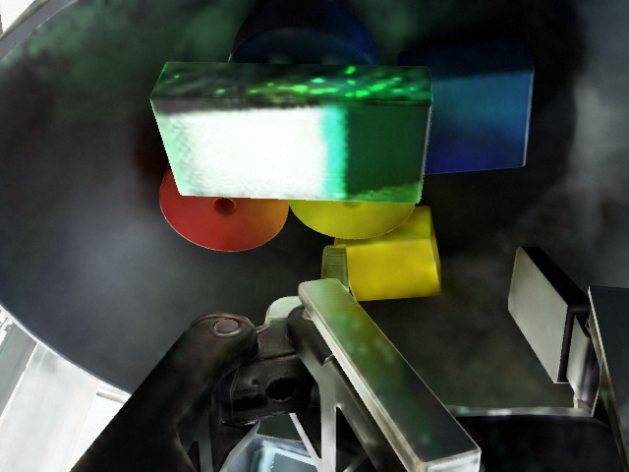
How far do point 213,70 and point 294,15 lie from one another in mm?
21

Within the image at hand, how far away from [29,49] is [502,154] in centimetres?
10.6

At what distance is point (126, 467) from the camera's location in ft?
0.268

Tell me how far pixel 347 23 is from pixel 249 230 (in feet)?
0.224

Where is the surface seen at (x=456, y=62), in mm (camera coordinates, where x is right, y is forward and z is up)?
(33, 130, 40)

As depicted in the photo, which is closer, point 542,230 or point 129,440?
point 129,440

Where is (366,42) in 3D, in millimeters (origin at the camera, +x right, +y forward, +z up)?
(12, 129, 44)

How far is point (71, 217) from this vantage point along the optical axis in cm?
15.4

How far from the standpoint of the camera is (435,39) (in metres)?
0.135

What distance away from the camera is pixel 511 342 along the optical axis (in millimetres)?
187

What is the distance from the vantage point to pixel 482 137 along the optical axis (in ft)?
0.453

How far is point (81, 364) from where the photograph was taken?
161mm

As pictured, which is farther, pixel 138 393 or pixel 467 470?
pixel 138 393

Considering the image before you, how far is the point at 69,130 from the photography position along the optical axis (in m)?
0.139

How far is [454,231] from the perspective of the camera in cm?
18.9

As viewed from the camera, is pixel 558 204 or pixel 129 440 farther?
pixel 558 204

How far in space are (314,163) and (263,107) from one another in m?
0.018
